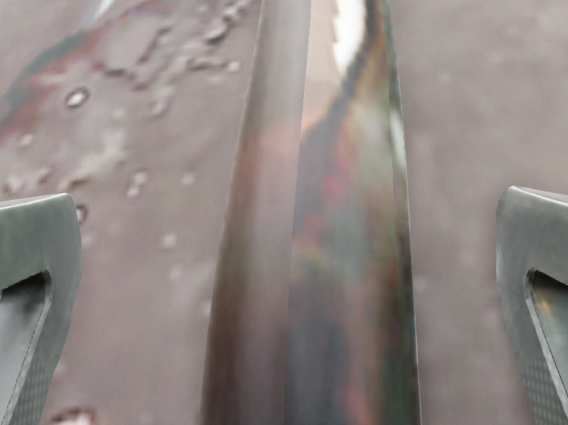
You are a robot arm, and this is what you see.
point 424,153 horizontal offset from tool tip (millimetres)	right 31
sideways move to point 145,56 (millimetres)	left 38
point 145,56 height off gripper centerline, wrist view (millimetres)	up 5
